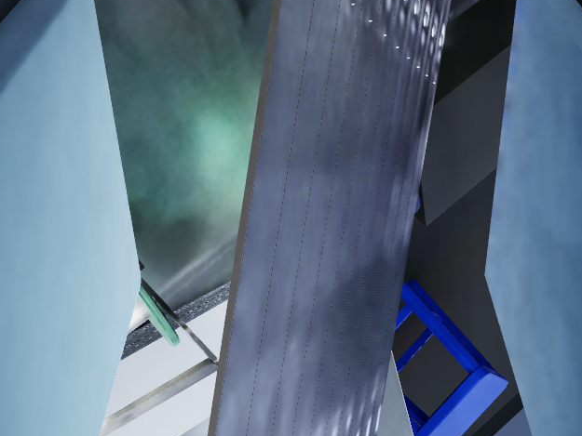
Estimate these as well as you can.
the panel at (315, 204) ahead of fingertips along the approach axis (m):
0.061
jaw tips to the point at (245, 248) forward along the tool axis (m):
0.034
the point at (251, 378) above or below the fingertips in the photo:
below
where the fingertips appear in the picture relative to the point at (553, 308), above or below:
above
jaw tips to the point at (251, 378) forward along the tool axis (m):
0.033
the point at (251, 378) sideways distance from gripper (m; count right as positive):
-0.009
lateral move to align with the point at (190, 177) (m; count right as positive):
-0.063
